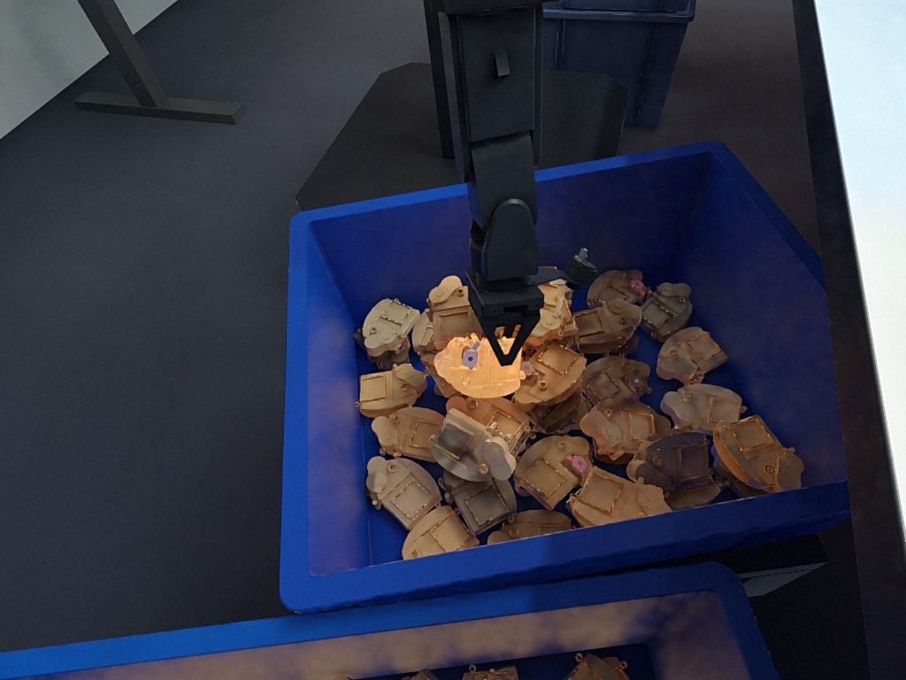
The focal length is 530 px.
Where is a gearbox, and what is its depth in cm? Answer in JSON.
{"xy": [606, 418], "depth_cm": 66.9}
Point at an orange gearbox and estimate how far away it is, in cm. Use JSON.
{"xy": [478, 374], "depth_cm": 62.6}
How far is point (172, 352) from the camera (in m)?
1.18
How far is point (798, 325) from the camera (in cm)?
62.1
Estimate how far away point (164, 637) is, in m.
0.45
